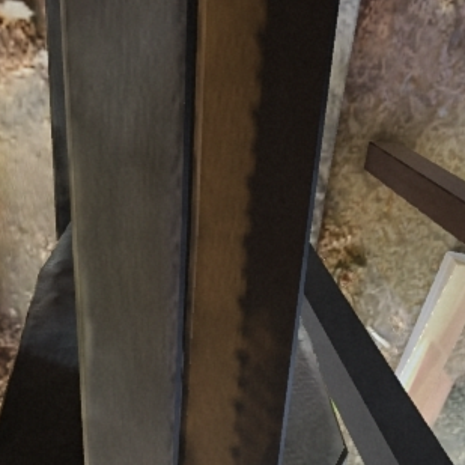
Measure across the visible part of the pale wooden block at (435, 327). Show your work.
Actual span ≈ 6.7 cm
Edge pixels: (418, 319), (458, 338)
Apparent span = √((458 − 418)² + (338 − 319)²) = 44 px
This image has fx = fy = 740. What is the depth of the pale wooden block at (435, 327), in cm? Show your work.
Distance from the camera = focal length × actual span / apparent span = 740 × 6.7 / 44 = 112.7 cm
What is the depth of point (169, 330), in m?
0.117
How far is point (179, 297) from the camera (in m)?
0.115
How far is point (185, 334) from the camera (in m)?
0.121
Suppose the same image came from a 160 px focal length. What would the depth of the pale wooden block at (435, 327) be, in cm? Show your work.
Distance from the camera = focal length × actual span / apparent span = 160 × 6.7 / 44 = 24.4 cm
